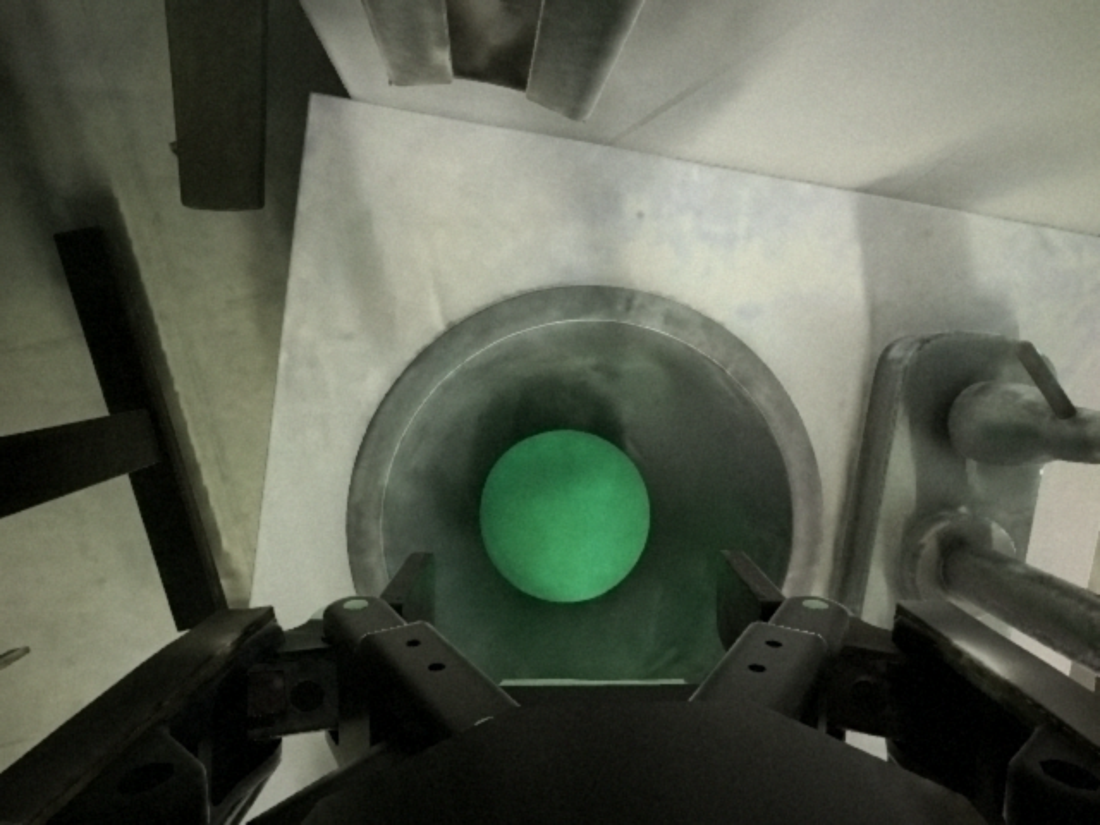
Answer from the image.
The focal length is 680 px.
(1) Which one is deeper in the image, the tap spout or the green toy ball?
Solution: The green toy ball
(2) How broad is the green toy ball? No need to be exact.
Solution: 6 cm
